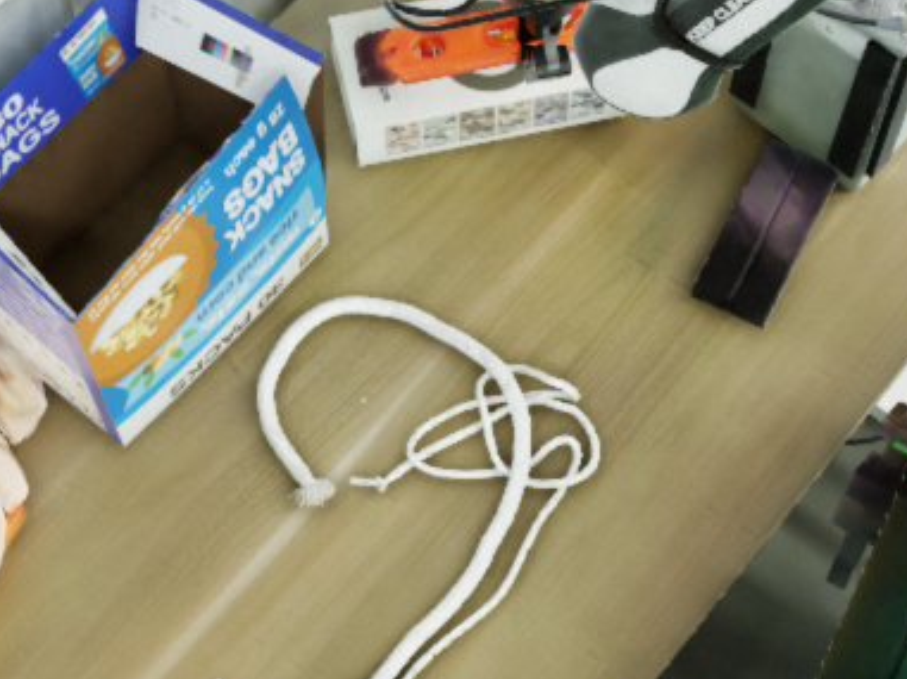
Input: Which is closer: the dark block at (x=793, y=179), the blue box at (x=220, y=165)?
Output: The blue box is closest.
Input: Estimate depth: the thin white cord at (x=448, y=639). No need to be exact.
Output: The camera is 1.5m from the thin white cord at (x=448, y=639).
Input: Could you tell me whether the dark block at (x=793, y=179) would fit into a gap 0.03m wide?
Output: No
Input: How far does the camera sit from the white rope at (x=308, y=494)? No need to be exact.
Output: 1.5m.
